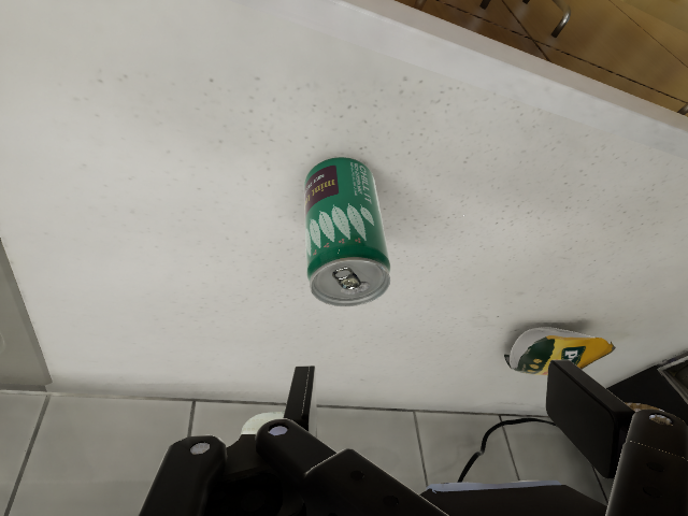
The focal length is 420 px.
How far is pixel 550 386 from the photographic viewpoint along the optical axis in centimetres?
15.3

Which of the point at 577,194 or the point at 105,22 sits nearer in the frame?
the point at 105,22

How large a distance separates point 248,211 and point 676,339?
68.3cm

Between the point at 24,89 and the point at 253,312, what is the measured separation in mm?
299

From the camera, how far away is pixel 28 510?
532mm

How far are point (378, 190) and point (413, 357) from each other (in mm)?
345

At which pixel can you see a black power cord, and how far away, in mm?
(466, 468), 685 mm

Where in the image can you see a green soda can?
(331, 249)

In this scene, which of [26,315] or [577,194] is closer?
[577,194]

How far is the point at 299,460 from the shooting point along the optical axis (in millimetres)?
96

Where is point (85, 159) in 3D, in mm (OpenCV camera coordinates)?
(-190, -72, 310)

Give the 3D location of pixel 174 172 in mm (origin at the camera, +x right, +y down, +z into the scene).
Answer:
(-131, -66, 326)

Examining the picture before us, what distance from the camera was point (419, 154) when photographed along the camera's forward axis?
1.088ft

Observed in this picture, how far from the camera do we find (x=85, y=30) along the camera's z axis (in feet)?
0.795

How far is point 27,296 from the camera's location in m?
0.433

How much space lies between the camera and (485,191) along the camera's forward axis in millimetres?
370

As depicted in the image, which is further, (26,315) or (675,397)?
(675,397)

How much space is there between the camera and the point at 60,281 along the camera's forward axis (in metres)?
0.419

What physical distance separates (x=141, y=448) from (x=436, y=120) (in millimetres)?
606
